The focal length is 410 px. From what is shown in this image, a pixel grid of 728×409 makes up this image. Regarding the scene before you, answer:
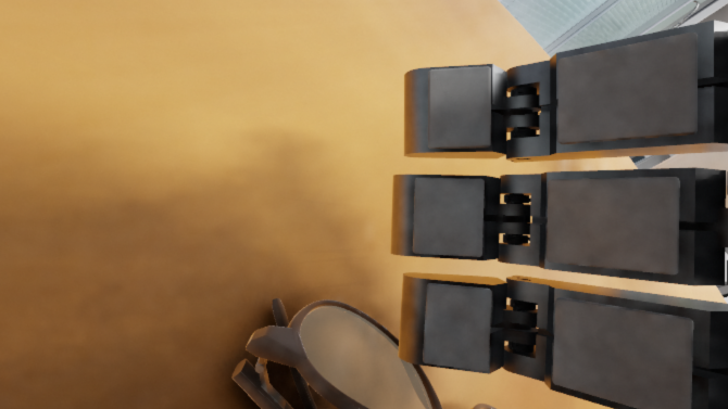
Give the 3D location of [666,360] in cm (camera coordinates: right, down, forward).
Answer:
(7.9, 4.1, 10.9)

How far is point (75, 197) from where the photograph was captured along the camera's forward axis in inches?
4.48

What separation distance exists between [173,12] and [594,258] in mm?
188

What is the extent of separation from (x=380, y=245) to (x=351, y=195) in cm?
2.7

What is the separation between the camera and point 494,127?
0.13 m

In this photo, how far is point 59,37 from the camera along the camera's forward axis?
0.13 metres

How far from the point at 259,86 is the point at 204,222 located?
81 mm

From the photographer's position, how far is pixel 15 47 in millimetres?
123

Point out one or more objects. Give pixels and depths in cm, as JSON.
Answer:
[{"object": "glasses", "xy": [348, 373], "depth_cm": 12.0}]

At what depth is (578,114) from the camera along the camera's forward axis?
121mm

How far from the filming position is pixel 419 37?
0.36 metres

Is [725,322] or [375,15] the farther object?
[375,15]

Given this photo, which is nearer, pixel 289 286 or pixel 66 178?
pixel 66 178

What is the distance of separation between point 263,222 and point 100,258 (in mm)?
55

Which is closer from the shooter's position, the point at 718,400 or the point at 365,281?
the point at 718,400

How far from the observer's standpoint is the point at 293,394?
12.9 cm

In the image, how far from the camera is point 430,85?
13.4 centimetres

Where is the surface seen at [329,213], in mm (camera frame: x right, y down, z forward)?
(-15, 4, 179)
